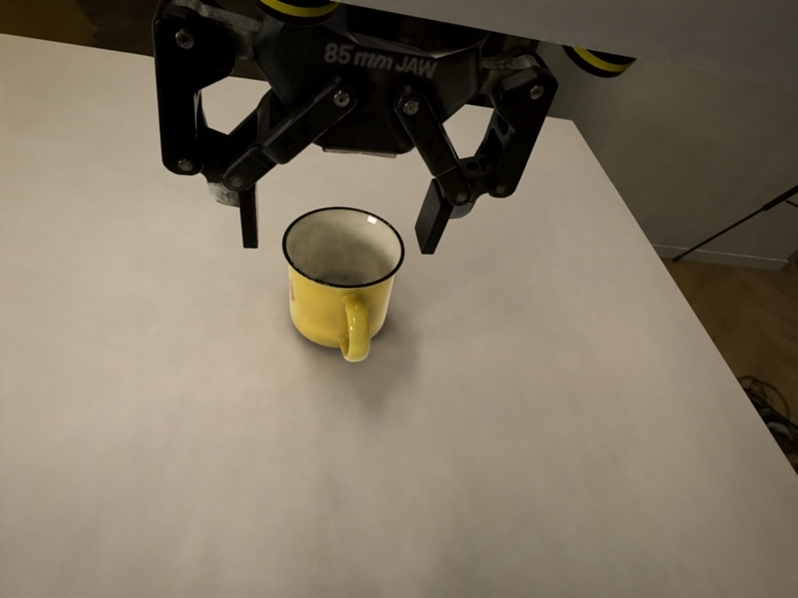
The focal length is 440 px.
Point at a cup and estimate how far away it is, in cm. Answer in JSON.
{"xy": [331, 288], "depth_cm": 32.3}
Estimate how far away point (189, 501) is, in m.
0.285
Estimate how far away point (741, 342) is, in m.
1.542
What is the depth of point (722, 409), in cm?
40.8
